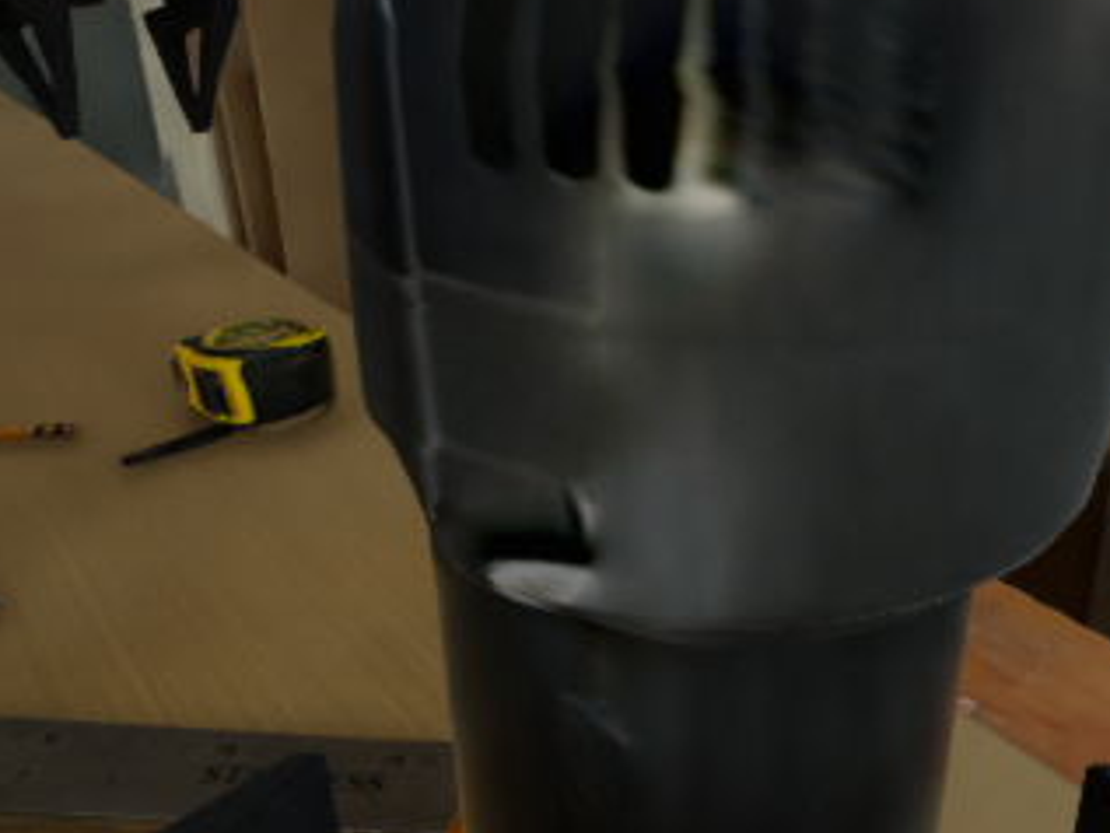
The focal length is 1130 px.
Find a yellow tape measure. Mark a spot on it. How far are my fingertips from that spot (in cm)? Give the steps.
Where the fingertips would meet: pixel (704, 808), depth ≈ 11.3 cm
Yellow tape measure: pixel (250, 358), depth ≈ 53.2 cm
Forward = object depth - fingertip depth = 53.2 - 11.3 = 41.9 cm
Right of the fingertips ≈ -21.8 cm
Down from the fingertips ≈ -9.3 cm
Total distance = √(forward² + right² + down²) = √(41.9² + (-21.8)² + (-9.3)²) = 48.1 cm
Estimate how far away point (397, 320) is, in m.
0.09
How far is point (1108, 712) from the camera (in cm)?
39.9
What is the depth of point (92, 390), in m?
0.60
